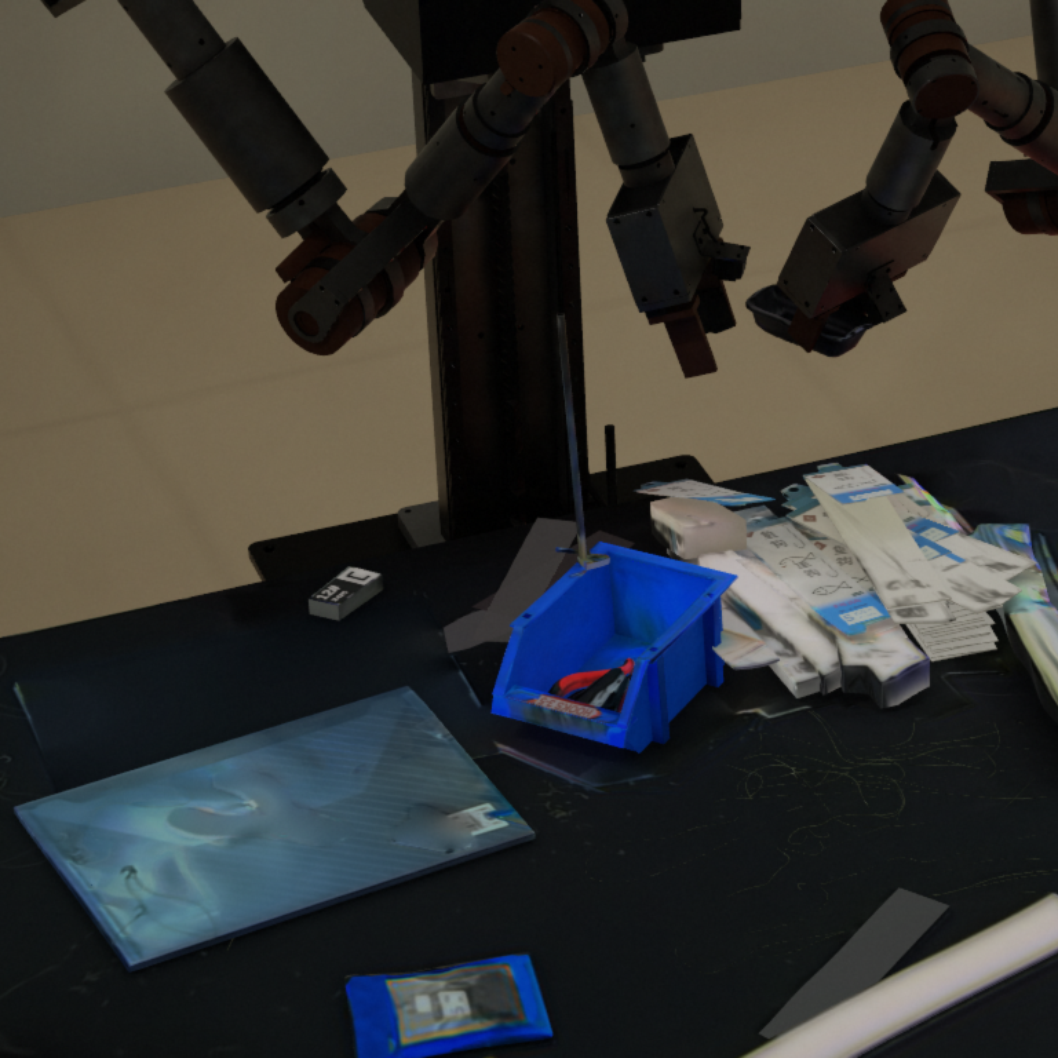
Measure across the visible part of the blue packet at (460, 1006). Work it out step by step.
Physical size ≈ 13.7 cm
Opposite edges: (350, 1021), (542, 995)
Size in the image = sqrt((542 - 350)^2 + (1021 - 995)^2) = 194 px
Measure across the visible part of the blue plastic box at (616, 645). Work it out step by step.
Physical size ≈ 17.4 cm
Opposite edges: (515, 619), (723, 673)
Size in the image = sqrt((723 - 515)^2 + (673 - 619)^2) = 215 px
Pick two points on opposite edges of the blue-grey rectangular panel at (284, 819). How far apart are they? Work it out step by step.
Physical size ≈ 32.8 cm
Opposite edges: (70, 890), (470, 758)
Size in the image = sqrt((470 - 70)^2 + (890 - 758)^2) = 421 px
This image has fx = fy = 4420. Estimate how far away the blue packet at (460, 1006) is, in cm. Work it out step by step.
Depth = focal length * physical size / size in the image = 4420 * 13.7 / 194 = 312.1 cm
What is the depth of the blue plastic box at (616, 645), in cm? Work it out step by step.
Depth = focal length * physical size / size in the image = 4420 * 17.4 / 215 = 357.7 cm
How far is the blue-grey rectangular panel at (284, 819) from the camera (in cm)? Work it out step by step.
Depth = focal length * physical size / size in the image = 4420 * 32.8 / 421 = 344.4 cm
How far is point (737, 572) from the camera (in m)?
3.557
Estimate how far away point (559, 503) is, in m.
4.290
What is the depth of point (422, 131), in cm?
402.5
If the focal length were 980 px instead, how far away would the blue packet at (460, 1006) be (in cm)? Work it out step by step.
Depth = focal length * physical size / size in the image = 980 * 13.7 / 194 = 69.2 cm
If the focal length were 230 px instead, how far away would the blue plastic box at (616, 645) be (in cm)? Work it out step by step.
Depth = focal length * physical size / size in the image = 230 * 17.4 / 215 = 18.6 cm
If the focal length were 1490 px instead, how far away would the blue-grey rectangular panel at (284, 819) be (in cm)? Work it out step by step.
Depth = focal length * physical size / size in the image = 1490 * 32.8 / 421 = 116.1 cm
